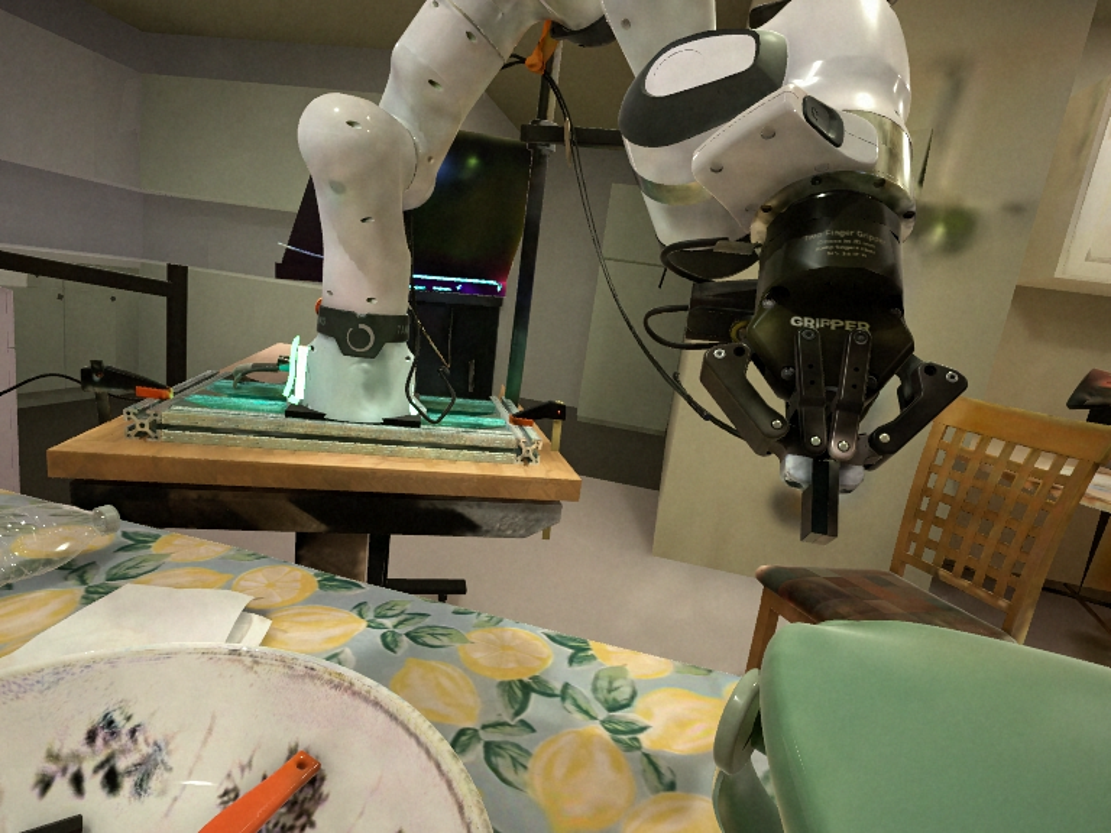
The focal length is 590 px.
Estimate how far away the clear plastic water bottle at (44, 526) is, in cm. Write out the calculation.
Real size ≈ 5.8 cm
Endpoints: (38, 504), (57, 568)
Size in the image = √((57 − 38)² + (568 − 504)²) = 67 px
Distance = focal length × real size ÷ size in the image = 590 × 5.8 ÷ 67 = 51.1 cm
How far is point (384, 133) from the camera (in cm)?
66.6
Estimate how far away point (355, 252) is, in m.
0.729
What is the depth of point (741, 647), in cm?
197.5
